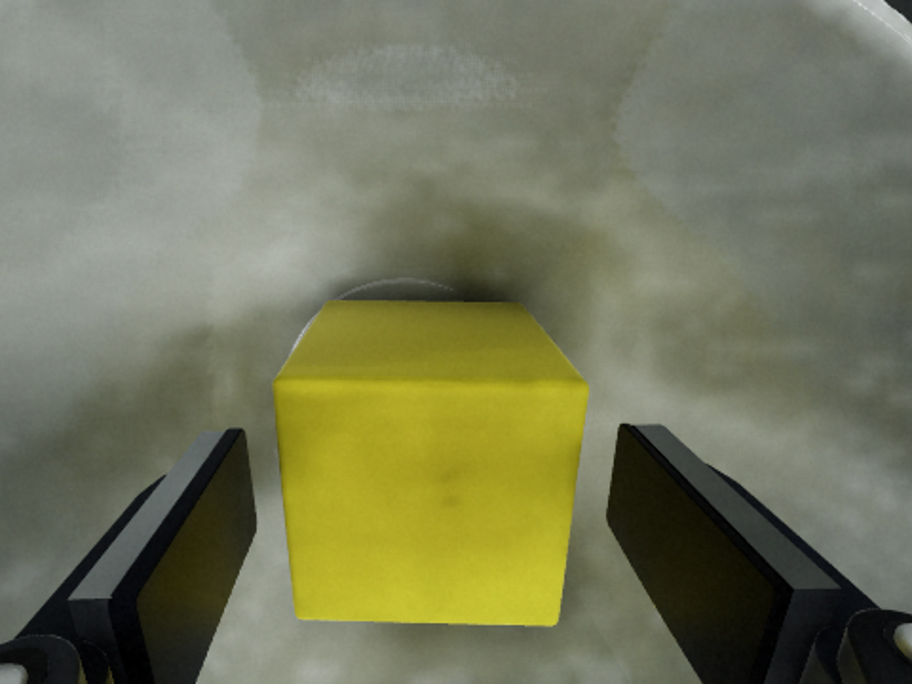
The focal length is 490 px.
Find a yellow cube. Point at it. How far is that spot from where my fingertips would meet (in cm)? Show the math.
Where the fingertips would meet: at (438, 456), depth ≈ 9.4 cm
Yellow cube: at (422, 460), depth ≈ 7.9 cm
Forward = object depth - fingertip depth = 7.9 - 9.4 = -1.5 cm
Right of the fingertips ≈ -0.4 cm
Down from the fingertips ≈ -0.3 cm
Total distance = √(forward² + right² + down²) = √((-1.5)² + (-0.4)² + (-0.3)²) = 1.6 cm
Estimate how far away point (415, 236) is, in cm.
11.3
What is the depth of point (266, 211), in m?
0.095
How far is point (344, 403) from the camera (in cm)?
7.6
